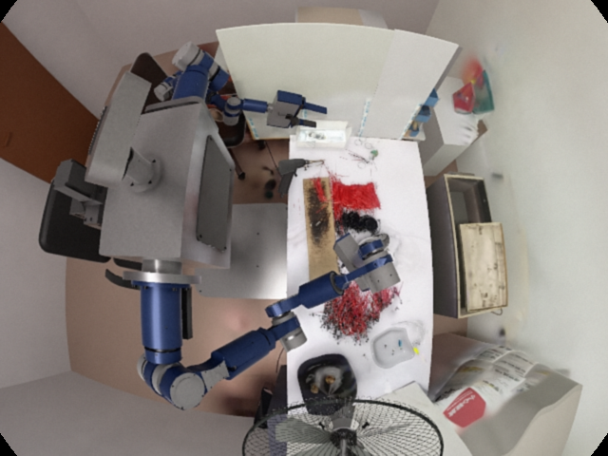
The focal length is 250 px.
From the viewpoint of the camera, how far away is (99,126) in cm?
22.3

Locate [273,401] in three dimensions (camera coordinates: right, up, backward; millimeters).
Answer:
(-142, -798, -969)

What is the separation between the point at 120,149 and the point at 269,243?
44.30 inches

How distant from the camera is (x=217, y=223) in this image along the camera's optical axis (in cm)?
50.0

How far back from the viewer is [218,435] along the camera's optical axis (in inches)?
44.84

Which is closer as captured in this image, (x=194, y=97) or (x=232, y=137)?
(x=194, y=97)

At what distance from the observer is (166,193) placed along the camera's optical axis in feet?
1.18

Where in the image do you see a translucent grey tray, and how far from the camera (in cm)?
(387, 353), 85.8 cm

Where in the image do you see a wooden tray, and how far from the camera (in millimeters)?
[475, 255], 1034 millimeters

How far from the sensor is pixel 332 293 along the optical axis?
1.689 ft

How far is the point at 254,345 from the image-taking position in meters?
0.47

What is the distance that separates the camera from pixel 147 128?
0.39 meters

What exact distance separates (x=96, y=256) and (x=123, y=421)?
112.2 centimetres

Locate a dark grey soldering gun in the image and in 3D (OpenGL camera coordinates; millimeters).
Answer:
[287, 171], at (-66, 226, -991)

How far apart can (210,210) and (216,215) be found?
34mm

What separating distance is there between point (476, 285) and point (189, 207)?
1.24 m

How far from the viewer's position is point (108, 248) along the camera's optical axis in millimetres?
341

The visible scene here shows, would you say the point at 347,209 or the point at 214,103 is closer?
the point at 214,103

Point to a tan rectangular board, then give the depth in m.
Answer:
(316, 257), 0.935 m

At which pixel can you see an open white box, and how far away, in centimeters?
[326, 130], 100.7 centimeters

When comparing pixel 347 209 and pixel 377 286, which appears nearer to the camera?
pixel 377 286

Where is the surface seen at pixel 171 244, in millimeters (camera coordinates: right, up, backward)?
(-199, -25, -343)
